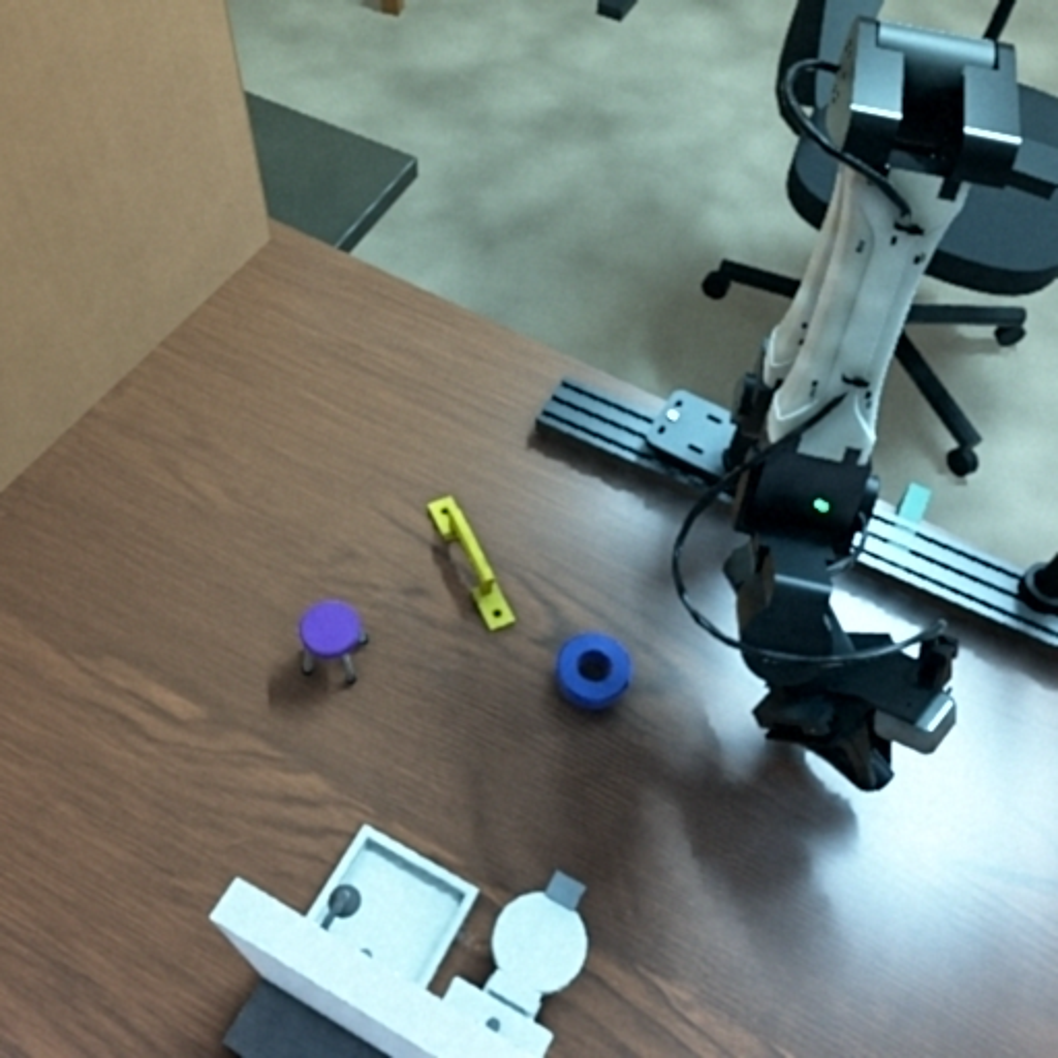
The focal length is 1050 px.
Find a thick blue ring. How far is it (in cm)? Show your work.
Pixel: (598, 643)
Edges: (594, 632), (594, 708)
Apparent span = 708 - 632 = 76 px
Real span ≈ 6.3 cm
Distance = focal length * real span / apparent span = 1050 * 6.3 / 76 = 87.0 cm
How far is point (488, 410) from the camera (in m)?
1.003
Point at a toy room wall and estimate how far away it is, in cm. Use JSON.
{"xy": [331, 963], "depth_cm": 55.3}
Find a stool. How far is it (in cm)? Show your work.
Pixel: (333, 629)
Edges: (299, 633), (355, 645)
Apparent span = sqrt((355 - 299)^2 + (645 - 633)^2) = 57 px
Real span ≈ 4.3 cm
Distance = focal length * real span / apparent span = 1050 * 4.3 / 57 = 79.2 cm
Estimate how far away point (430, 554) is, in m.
0.913
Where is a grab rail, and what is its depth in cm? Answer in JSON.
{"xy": [451, 530], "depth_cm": 91.1}
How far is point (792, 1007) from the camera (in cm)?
73.2
